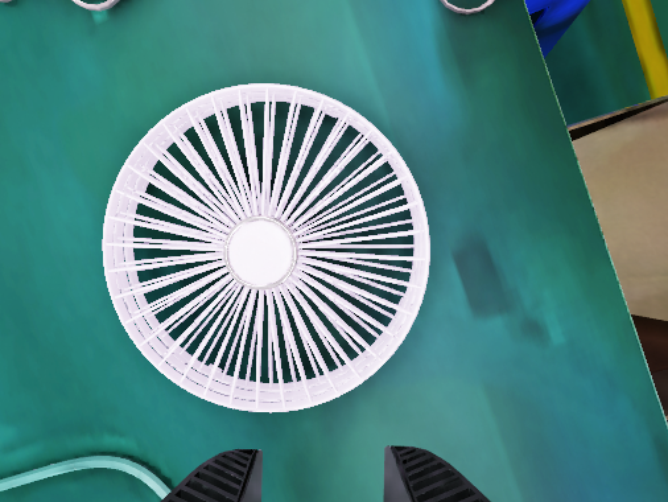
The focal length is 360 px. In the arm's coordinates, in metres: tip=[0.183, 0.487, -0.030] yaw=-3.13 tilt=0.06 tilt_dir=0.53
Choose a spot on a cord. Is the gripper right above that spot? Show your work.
Cord: pixel (160, 488)
Going straight down, the gripper lands at: (328, 366)
Offset right in the image ≈ -0.085 m
Offset up in the image ≈ -0.062 m
Image right, in the arm's axes = (cos(yaw), sin(yaw)) = (cos(-3.13), sin(-3.13)) = (-1.000, -0.012)
Image up, in the arm's axes = (-sin(yaw), cos(yaw)) = (0.012, -1.000)
Move = offset right × image right + offset up × image up = -0.085 × (-1.000, -0.012) + (-0.062) × (0.012, -1.000) = (0.084, 0.063) m
Goal = tip + move = (0.183, 0.487) + (0.084, 0.063) = (0.267, 0.550) m
Length of the move = √(0.084² + 0.063²) = 0.105 m
Lined up (within 0.02 m)? 0.105 ≥ 0.02, so no
